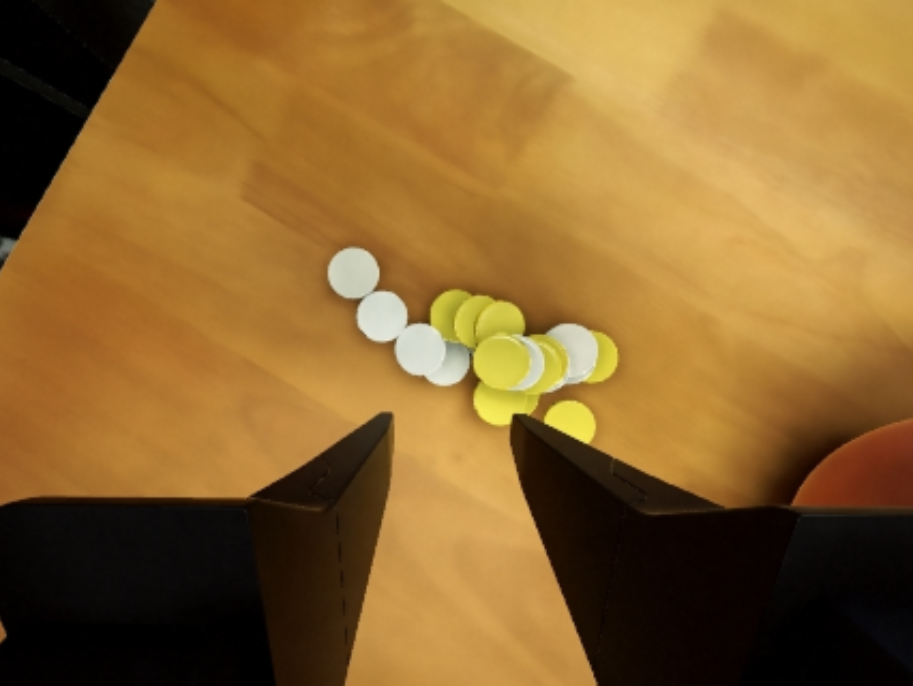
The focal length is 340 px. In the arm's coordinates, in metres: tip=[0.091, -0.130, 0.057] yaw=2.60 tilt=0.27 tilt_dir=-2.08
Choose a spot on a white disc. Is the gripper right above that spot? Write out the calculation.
White disc: pixel (348, 271)
Going straight down, the gripper lands at: (440, 390)
Gap right in the image ~ -0.051 m
Gap up in the image ~ 0.066 m
Image right, in the arm's axes = (cos(yaw), sin(yaw)) = (cos(2.60), sin(2.60)) = (-0.857, 0.516)
Image up, in the arm's axes = (-sin(yaw), cos(yaw)) = (-0.516, -0.857)
Move = gap right * image right + gap up * image up = -0.051 * (-0.857, 0.516) + 0.066 * (-0.516, -0.857) = (0.010, -0.083) m
Goal = tip + move = (0.091, -0.130) + (0.010, -0.083) = (0.101, -0.213) m
Distance to move = sqrt(0.010**2 + (-0.083)**2) = 0.084 m
Lined up (within 0.02 m)? 0.084 >= 0.02, so no
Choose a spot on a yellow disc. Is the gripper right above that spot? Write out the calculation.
Yellow disc: pixel (511, 369)
Going straight down, the gripper lands at: (440, 390)
Gap right in the image ~ 0.034 m
Gap up in the image ~ 0.013 m
Image right, in the arm's axes = (cos(yaw), sin(yaw)) = (cos(2.60), sin(2.60)) = (-0.857, 0.516)
Image up, in the arm's axes = (-sin(yaw), cos(yaw)) = (-0.516, -0.857)
Move = gap right * image right + gap up * image up = 0.034 * (-0.857, 0.516) + 0.013 * (-0.516, -0.857) = (-0.036, 0.006) m
Goal = tip + move = (0.091, -0.130) + (-0.036, 0.006) = (0.055, -0.124) m
Distance to move = sqrt((-0.036)**2 + 0.006**2) = 0.036 m
Lined up (within 0.02 m)? 0.036 >= 0.02, so no
